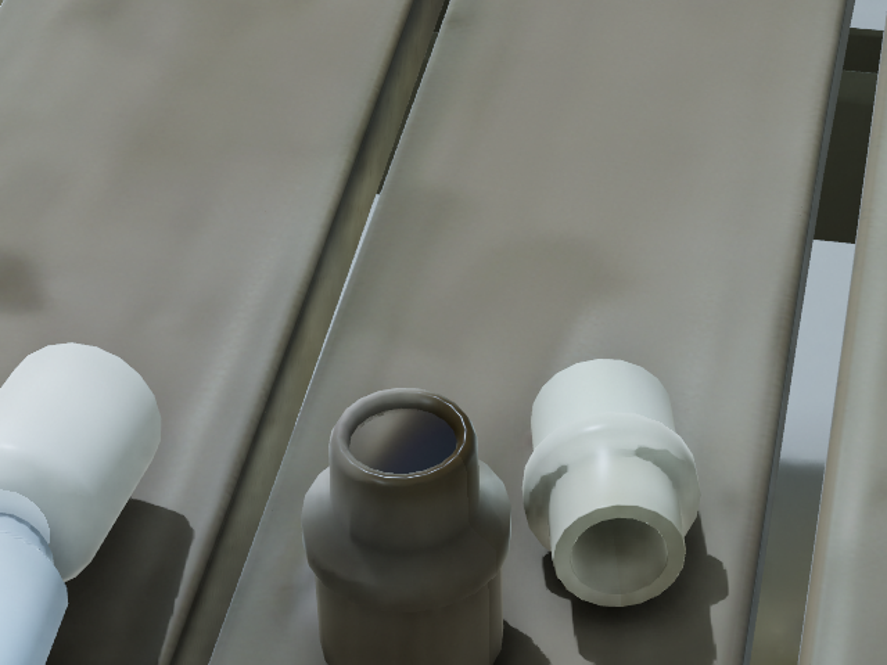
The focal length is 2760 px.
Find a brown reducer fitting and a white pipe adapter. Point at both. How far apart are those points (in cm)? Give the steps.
Brown reducer fitting: at (427, 510), depth ≈ 43.0 cm
White pipe adapter: at (585, 468), depth ≈ 46.0 cm
Gap across the image ≈ 2.7 cm
Depth gap = 46.0 − 43.0 = 3.0 cm
Total distance = √(gap across the image² + depth gap²) = √(2.7² + 3.0²) = 4.0 cm
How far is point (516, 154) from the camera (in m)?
0.569
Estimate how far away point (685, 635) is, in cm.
46.3
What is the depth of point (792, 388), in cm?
155.3
